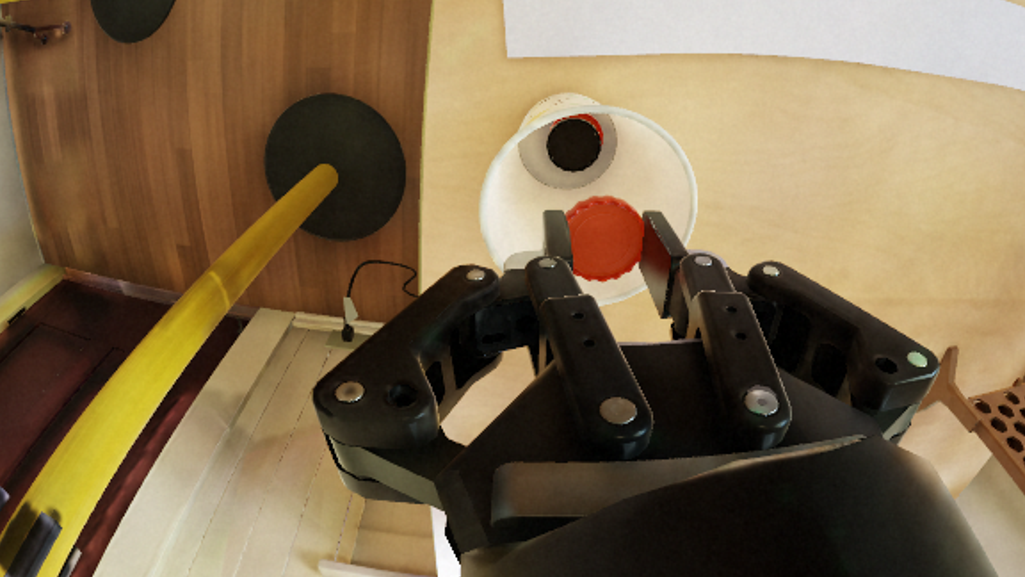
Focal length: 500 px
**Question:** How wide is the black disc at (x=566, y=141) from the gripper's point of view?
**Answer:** roughly 3.2 cm

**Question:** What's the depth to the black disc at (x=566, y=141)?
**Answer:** roughly 27.8 cm

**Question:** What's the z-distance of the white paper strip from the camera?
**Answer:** roughly 26.6 cm

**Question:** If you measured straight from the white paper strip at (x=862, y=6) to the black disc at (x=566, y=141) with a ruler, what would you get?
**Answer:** roughly 22.3 cm

